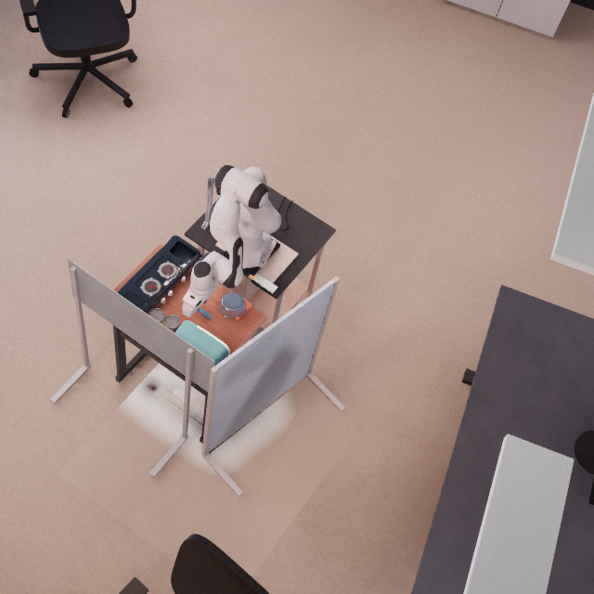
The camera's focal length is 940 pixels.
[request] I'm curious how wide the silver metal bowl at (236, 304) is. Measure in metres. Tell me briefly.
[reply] 0.12 metres wide.
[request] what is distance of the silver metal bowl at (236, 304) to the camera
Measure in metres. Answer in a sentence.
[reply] It's 4.03 metres away.
